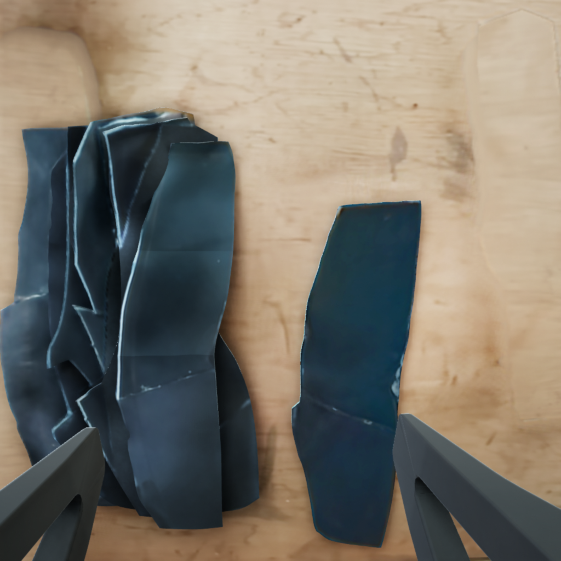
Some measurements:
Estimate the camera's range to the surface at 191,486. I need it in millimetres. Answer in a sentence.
Seen from the camera, the surface at 191,486 lies at a depth of 231 millimetres.
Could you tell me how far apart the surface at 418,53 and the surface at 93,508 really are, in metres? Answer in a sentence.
In the real scene, the surface at 418,53 and the surface at 93,508 are separated by 0.222 metres, point to point.
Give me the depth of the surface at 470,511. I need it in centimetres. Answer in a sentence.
Looking through the camera, the surface at 470,511 is about 7.5 centimetres away.
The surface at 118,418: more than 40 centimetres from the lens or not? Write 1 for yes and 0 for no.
0
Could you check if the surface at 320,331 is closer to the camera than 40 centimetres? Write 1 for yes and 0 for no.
1
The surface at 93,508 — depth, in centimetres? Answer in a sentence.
The camera is separated from the surface at 93,508 by 10.3 centimetres.
